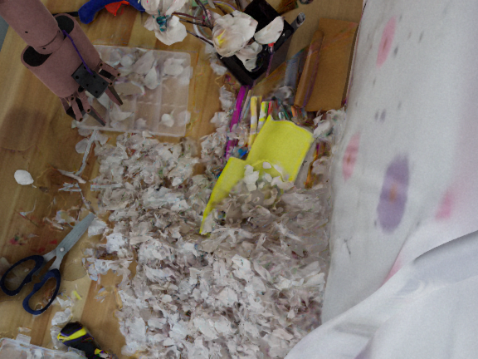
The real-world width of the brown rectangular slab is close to 8 centimeters.
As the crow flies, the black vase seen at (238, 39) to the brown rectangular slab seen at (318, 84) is 21 centimeters.
